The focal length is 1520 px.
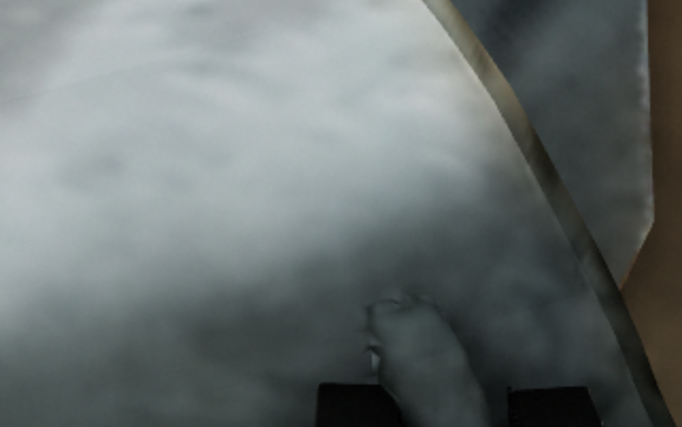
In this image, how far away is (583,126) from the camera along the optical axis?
258mm

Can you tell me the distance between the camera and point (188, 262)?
0.16 meters

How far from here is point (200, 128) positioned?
166 mm

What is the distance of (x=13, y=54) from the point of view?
168 mm

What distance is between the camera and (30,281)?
0.545 feet

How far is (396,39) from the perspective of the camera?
0.553 feet

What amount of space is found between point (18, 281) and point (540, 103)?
0.380 ft

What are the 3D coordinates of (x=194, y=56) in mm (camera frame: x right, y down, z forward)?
(-16, -17, 169)

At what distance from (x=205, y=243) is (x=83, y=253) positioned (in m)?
0.01

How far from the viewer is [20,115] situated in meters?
0.17

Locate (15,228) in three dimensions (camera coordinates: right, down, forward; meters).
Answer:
(-0.036, 0.002, 0.166)

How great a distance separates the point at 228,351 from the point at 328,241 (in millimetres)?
16

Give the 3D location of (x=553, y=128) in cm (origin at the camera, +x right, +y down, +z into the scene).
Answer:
(3.6, -1.4, 25.7)

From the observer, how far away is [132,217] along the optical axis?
0.16 meters

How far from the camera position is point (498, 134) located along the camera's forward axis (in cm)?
16.7

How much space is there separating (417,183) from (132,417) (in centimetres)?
4.0

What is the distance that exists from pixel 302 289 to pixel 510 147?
0.03 m
